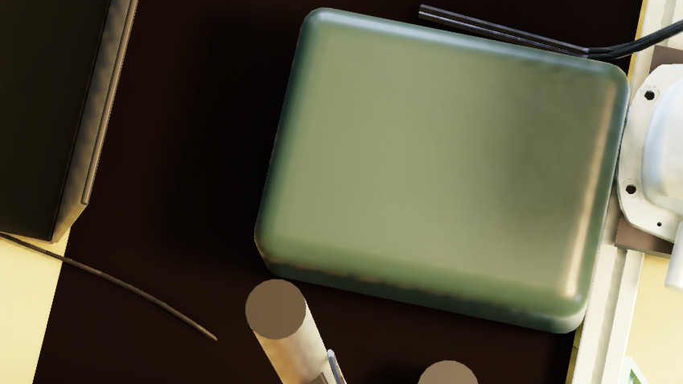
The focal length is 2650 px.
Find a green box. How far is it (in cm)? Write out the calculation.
Pixel: (466, 193)
Edges: (276, 136), (607, 203)
Apparent size = √((607 - 276)² + (203 - 136)²) = 338 px
Actual size ≈ 26.7 cm
Distance from the camera = focal length × actual size / apparent size = 2650 × 26.7 / 338 = 209.3 cm
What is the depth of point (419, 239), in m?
2.08
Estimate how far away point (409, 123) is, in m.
2.10
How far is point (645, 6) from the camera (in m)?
2.25
